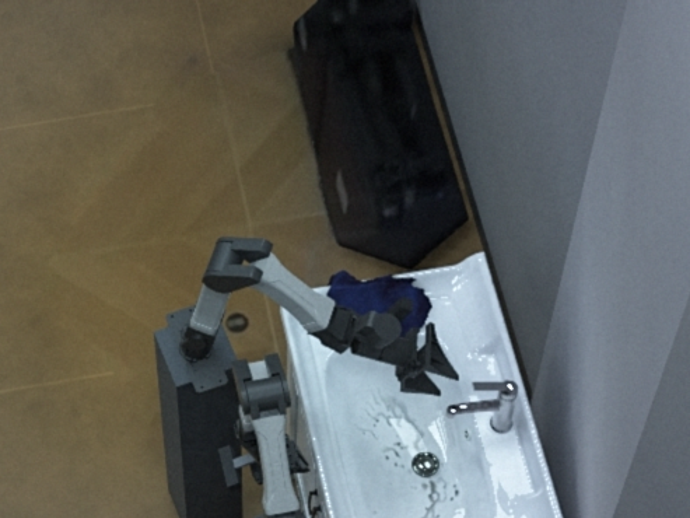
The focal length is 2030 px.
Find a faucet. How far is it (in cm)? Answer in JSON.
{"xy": [496, 406], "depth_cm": 405.2}
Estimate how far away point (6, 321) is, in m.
5.17
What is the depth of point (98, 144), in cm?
544.5
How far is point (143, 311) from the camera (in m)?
5.17
